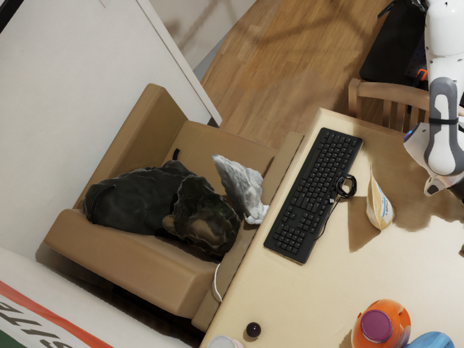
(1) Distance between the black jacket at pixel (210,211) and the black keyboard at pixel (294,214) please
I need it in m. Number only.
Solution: 0.3
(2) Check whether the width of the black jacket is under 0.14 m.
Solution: no
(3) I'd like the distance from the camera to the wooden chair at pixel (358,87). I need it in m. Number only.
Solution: 1.7
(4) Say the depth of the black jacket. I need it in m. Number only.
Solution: 1.7
